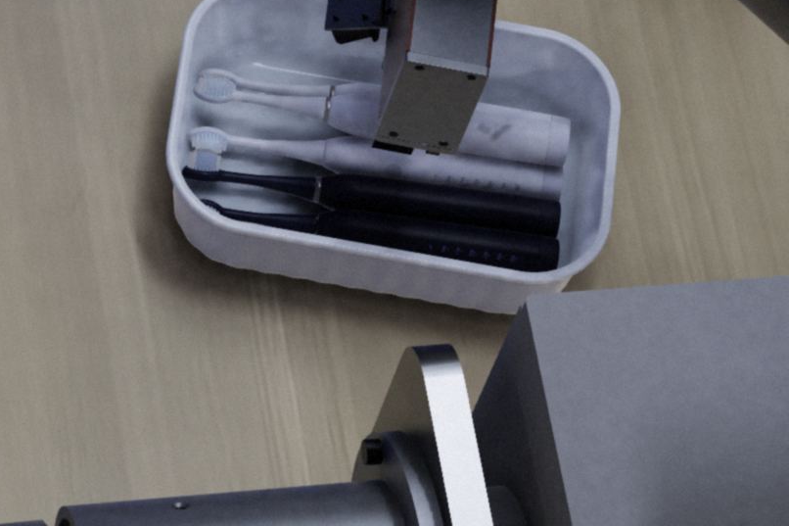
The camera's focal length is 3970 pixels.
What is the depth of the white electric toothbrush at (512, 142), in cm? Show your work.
Real size ≈ 2.4 cm
Edge pixels: (510, 159), (517, 116)
Size in pixels = √((517 - 510)² + (159 - 116)²) = 44 px
Depth = focal length × real size / size in pixels = 3970 × 2.4 / 44 = 216.5 cm
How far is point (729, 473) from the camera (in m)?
1.445
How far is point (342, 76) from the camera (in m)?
2.244
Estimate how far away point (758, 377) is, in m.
1.466
